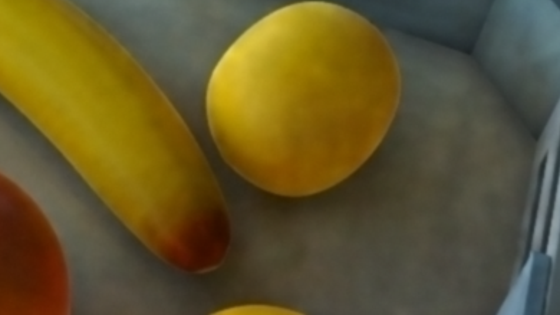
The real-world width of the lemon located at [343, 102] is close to 5.9cm.
